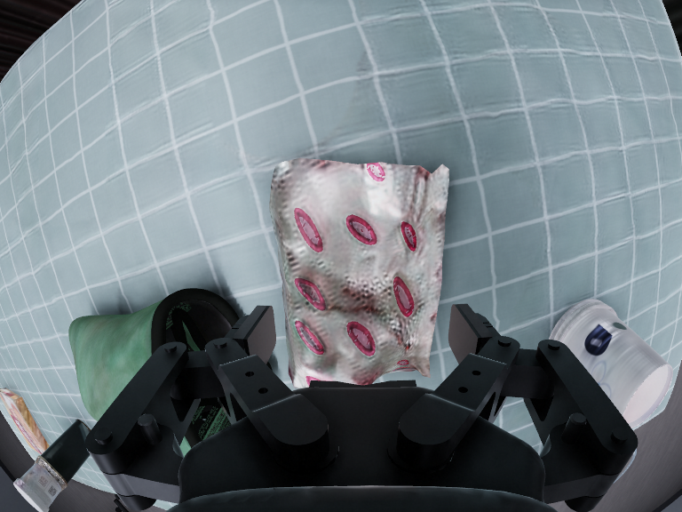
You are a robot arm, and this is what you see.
Which one's nearer, pixel (x=60, y=272) or pixel (x=116, y=121)?
Pixel (x=116, y=121), I think.
Between the dark green tin @ (x=64, y=452) and pixel (x=241, y=438), what's closest to the camera?
I'd say pixel (x=241, y=438).
Of pixel (x=260, y=438) and pixel (x=282, y=186), which sits deeper in the scene?
Pixel (x=282, y=186).
Pixel (x=260, y=438) from the dark green tin @ (x=64, y=452), distance?
About 40.6 cm.
Depth estimate for pixel (x=172, y=168), please.
About 19.5 cm.
